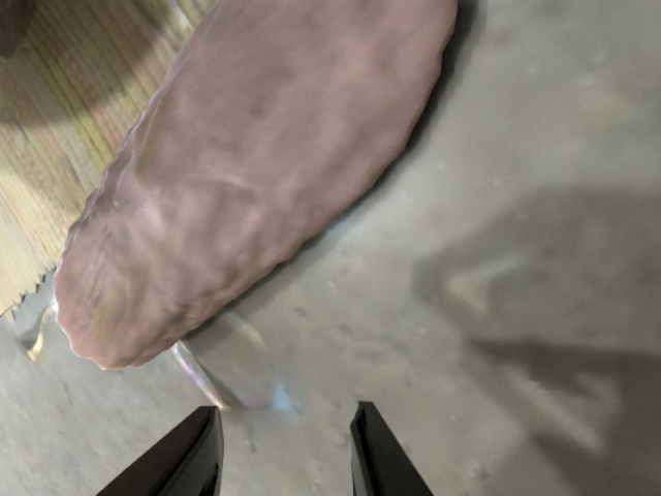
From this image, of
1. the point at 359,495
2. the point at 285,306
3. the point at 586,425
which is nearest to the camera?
the point at 359,495

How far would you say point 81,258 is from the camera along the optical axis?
6.04 inches

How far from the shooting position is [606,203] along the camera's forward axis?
118mm

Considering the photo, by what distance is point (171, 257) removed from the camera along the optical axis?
0.470ft

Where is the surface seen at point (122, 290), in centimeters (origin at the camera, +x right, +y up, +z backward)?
(-8.4, -1.7, -15.1)

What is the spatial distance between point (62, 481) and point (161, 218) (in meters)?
0.365

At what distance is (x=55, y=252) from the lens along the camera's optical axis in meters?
0.248

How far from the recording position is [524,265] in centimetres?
13.3

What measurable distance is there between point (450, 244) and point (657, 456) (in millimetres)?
103

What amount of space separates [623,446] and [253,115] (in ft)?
0.575

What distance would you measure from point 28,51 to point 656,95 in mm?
285

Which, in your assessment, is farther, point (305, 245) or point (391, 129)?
point (305, 245)

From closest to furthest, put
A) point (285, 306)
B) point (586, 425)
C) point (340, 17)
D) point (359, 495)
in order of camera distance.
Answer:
point (359, 495)
point (340, 17)
point (586, 425)
point (285, 306)

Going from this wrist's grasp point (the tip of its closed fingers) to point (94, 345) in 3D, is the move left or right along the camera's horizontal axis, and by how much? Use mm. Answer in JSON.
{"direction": "left", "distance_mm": 96}

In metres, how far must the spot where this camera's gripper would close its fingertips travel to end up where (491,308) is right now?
0.091

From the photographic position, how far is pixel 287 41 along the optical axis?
11.2 centimetres

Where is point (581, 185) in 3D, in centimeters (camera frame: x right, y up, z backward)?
(8.0, 2.0, -11.9)

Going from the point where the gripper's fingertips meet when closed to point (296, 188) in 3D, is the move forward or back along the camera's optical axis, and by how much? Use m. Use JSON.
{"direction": "forward", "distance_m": 0.043}

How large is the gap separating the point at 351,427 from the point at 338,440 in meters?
0.135

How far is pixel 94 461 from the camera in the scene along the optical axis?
0.311 m

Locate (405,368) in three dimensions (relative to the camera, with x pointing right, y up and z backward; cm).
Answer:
(3.3, -5.3, -16.4)

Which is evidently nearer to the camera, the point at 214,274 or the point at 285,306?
the point at 214,274

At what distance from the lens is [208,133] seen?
0.124 metres

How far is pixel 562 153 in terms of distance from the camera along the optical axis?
0.119 metres

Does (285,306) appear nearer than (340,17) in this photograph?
No

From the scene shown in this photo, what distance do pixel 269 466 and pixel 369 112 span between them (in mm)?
206

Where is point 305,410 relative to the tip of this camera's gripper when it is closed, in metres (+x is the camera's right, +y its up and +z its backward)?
(-0.004, -0.042, -0.109)
